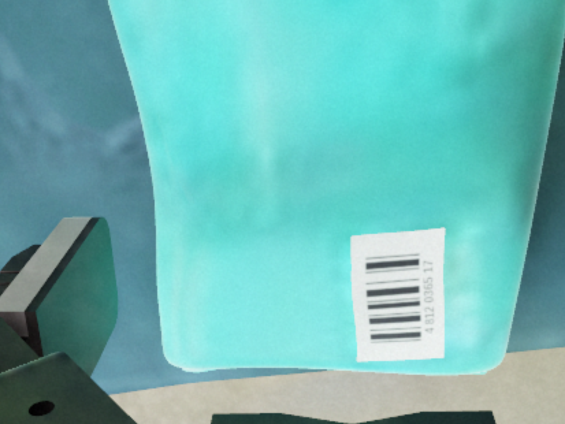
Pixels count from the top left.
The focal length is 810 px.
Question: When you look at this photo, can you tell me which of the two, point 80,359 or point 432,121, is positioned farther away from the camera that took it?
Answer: point 432,121

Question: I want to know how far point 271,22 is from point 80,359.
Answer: approximately 6.6 cm

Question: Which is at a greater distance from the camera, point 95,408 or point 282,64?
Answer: point 282,64

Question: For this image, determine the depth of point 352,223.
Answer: approximately 17.0 cm

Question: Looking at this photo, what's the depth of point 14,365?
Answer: approximately 9.8 cm

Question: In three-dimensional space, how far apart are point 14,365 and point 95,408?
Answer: approximately 2.2 cm

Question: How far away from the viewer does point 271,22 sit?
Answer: approximately 14.3 cm

